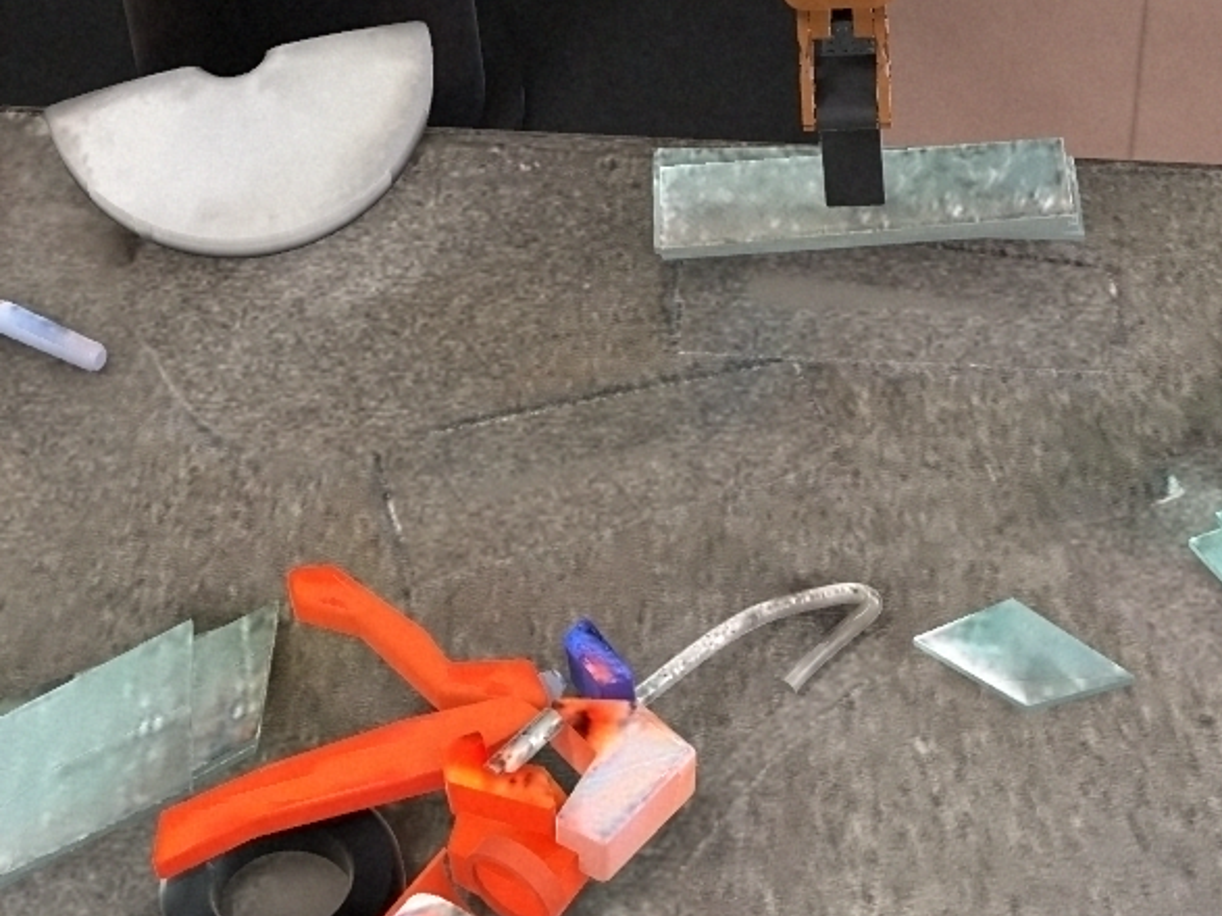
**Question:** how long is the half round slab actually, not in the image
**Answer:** It measures roughly 0.4 ft.

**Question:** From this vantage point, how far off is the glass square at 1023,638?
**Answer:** 6.6 ft from the camera.

